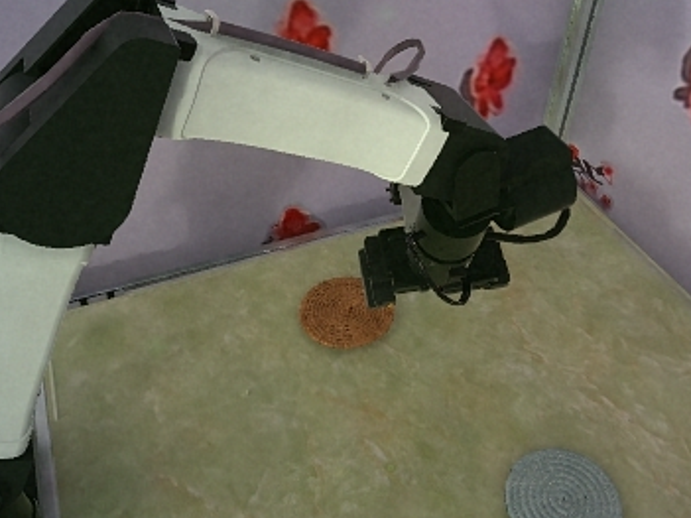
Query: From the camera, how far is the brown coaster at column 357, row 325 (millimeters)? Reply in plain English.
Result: I'd estimate 729 millimeters.
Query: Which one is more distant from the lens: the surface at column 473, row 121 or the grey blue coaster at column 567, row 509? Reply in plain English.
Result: It would be the grey blue coaster at column 567, row 509.
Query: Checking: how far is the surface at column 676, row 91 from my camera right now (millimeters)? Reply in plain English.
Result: About 736 millimeters.
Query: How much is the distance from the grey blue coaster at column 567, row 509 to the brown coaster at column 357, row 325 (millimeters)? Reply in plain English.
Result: roughly 285 millimeters
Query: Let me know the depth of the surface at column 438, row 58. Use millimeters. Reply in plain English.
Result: It's 811 millimeters away.
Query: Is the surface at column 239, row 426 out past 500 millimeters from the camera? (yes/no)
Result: yes
